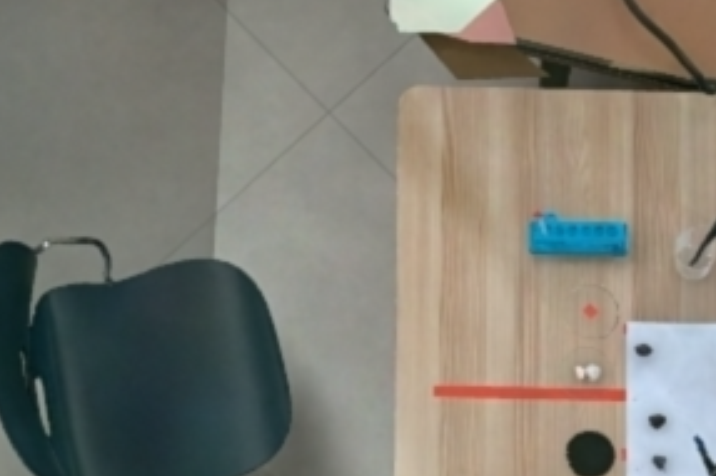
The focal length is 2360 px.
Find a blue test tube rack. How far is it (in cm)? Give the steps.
Pixel: (570, 235)
Edge pixels: (529, 232), (628, 235)
Apparent size = √((628 - 529)² + (235 - 232)²) = 99 px
True size ≈ 17.0 cm
Distance from the camera = focal length × true size / apparent size = 2360 × 17.0 / 99 = 405.3 cm
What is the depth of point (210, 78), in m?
4.82
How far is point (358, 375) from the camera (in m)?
4.74
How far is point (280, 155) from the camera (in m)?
4.81
